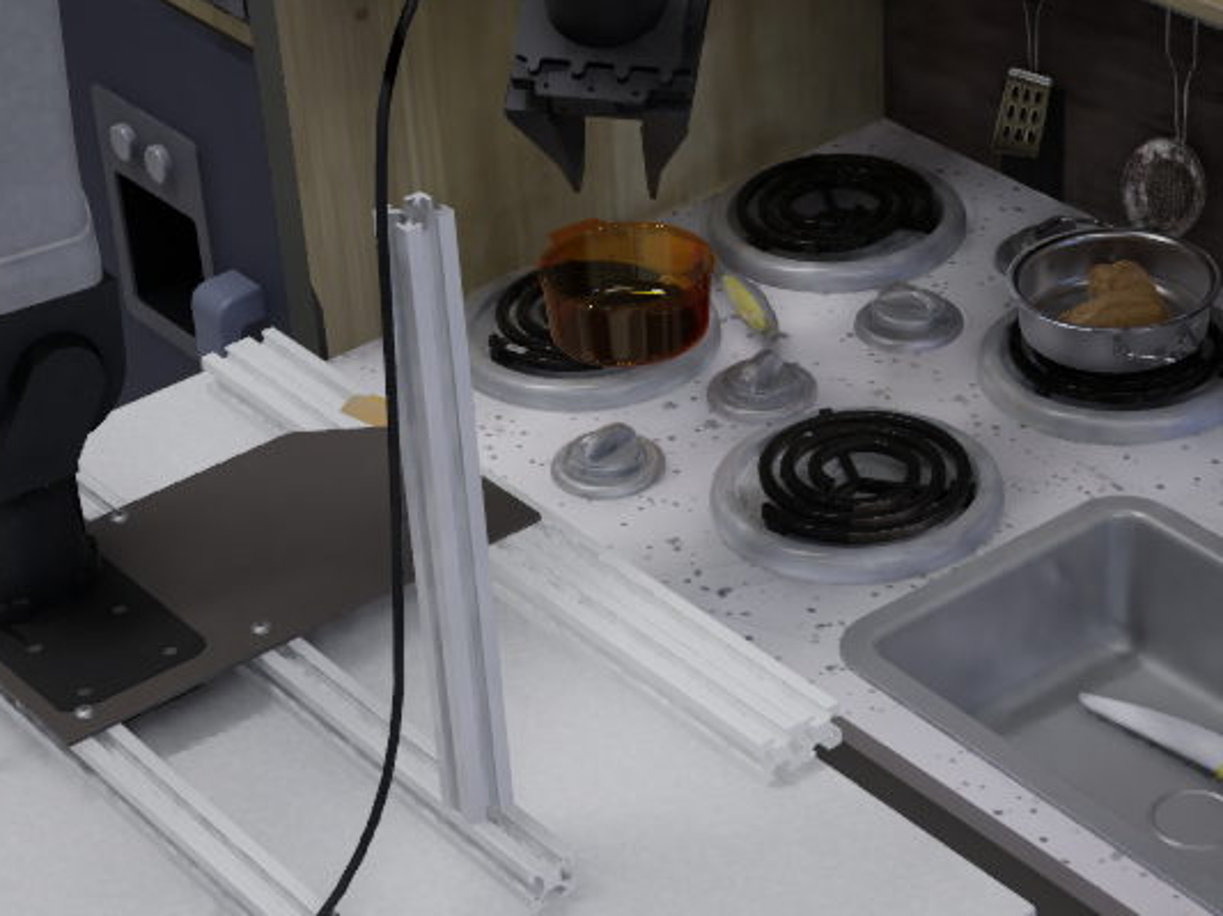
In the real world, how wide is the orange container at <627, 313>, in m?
0.08
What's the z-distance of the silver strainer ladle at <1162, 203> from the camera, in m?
1.63
